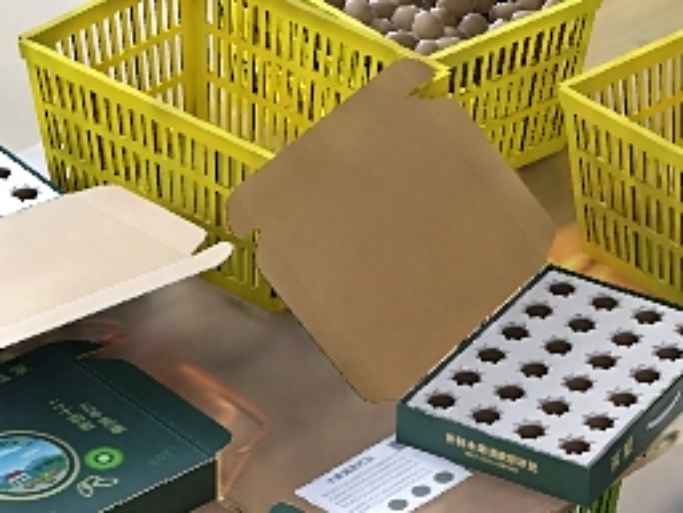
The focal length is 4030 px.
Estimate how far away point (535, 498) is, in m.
5.49
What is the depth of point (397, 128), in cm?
577.2
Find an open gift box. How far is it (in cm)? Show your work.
Location: (365, 198)
Opposite edges: (285, 146), (645, 450)
Span in pixels = sqrt((645 - 285)**2 + (450 - 146)**2) = 471 px
Real span ~ 65.9 cm
Depth = focal length * real span / span in pixels = 4030 * 65.9 / 471 = 563.9 cm
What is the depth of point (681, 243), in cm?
582.6
